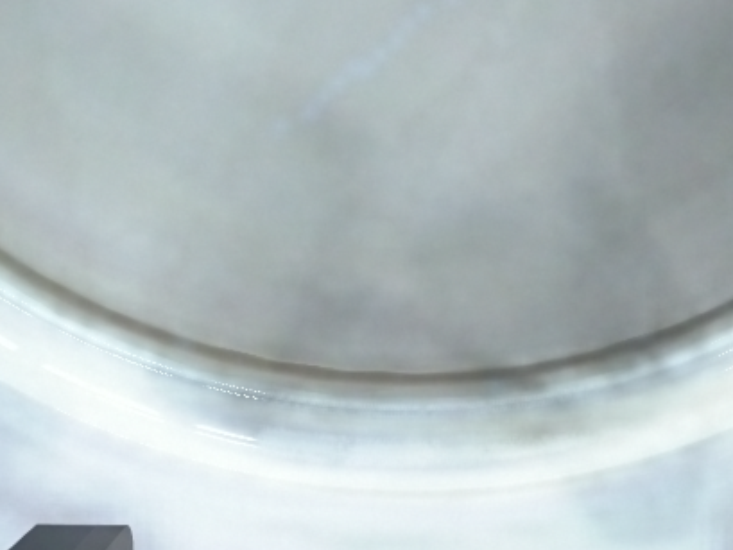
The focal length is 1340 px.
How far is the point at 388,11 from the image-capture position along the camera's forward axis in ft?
0.356

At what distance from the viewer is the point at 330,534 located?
0.394 feet

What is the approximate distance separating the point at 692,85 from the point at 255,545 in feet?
0.183

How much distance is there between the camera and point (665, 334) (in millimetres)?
109

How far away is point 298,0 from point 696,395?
46 millimetres

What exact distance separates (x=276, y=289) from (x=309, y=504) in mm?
21

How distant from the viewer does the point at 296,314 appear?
0.111 meters

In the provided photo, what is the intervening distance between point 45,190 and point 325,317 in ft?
0.083

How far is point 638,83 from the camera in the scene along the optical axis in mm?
107

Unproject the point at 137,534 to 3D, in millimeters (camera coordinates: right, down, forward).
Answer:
(-20, 23, 123)

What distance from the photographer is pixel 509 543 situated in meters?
0.119

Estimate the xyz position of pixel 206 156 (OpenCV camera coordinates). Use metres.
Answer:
(-0.013, -0.010, 0.111)

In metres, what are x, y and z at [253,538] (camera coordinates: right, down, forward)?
(-0.010, 0.023, 0.121)

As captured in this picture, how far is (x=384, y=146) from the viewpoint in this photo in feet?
0.359

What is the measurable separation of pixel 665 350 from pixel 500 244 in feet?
0.053

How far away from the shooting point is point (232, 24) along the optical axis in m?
0.110

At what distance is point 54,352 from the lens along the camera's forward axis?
0.115 m

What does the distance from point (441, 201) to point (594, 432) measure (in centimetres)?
2.4
